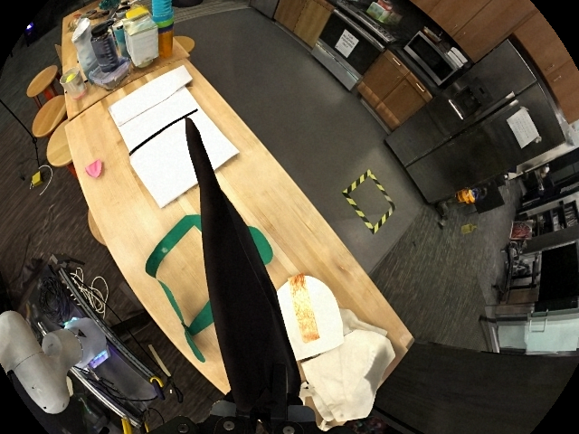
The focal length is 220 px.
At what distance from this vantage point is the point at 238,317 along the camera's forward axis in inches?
3.11

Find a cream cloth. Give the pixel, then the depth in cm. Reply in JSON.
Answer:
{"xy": [348, 381], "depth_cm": 54.5}

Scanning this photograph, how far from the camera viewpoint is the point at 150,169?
0.576 metres

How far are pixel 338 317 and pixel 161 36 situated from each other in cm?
119.4

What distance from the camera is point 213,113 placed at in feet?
2.296

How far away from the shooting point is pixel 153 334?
124.9cm

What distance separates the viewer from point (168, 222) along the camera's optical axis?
0.572 meters

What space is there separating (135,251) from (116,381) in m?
0.493

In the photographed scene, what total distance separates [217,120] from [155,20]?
523mm

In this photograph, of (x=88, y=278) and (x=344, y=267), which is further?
(x=88, y=278)

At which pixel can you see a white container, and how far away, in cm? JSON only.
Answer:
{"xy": [137, 48], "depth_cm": 52.3}

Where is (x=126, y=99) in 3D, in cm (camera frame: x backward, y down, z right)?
(-59.8, -44.3, -61.3)

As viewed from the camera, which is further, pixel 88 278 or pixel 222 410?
pixel 88 278

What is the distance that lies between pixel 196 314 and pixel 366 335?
1.628 feet

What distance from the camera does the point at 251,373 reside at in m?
0.073

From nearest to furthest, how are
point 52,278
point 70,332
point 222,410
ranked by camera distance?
point 222,410 → point 70,332 → point 52,278

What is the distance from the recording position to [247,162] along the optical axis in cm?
69.0

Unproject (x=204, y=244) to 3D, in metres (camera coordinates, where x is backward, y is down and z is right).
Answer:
(-0.077, 0.010, -0.031)

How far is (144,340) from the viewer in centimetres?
121.3
